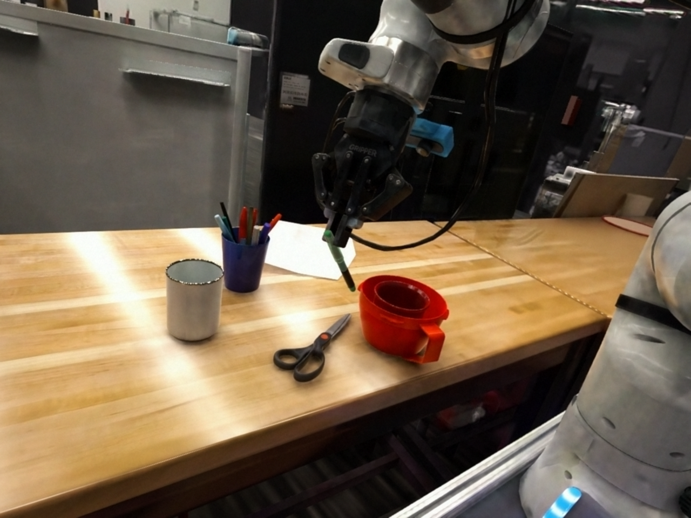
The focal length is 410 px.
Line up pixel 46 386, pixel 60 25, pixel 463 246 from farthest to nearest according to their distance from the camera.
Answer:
pixel 60 25
pixel 463 246
pixel 46 386

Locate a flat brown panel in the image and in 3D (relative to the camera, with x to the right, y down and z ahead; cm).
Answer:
(582, 196), at (99.9, -26.3, 174.5)

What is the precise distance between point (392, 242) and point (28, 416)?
0.83 metres

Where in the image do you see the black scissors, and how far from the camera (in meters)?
(307, 353), 0.583 meters

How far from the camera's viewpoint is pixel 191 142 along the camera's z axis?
1.66 metres

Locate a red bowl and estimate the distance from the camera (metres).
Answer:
(400, 334), 0.594 metres

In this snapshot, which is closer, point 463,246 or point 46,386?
point 46,386

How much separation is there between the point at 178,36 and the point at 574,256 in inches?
61.16

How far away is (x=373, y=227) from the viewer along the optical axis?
1171 millimetres

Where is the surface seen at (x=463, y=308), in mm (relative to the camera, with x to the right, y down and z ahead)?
(235, 98, 821)

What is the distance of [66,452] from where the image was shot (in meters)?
0.39

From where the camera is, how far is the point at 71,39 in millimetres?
1525

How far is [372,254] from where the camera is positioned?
0.99 meters

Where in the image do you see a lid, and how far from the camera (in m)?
(625, 222), 1.870 m

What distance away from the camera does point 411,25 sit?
16.91 inches

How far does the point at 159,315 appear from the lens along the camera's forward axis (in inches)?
24.30

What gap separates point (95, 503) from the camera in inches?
15.01

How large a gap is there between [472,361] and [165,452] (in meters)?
0.46

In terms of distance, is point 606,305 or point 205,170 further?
point 205,170

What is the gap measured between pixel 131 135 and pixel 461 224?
132.8 cm

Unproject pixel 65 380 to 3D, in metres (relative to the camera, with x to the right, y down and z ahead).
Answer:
(-0.321, 0.139, 0.473)
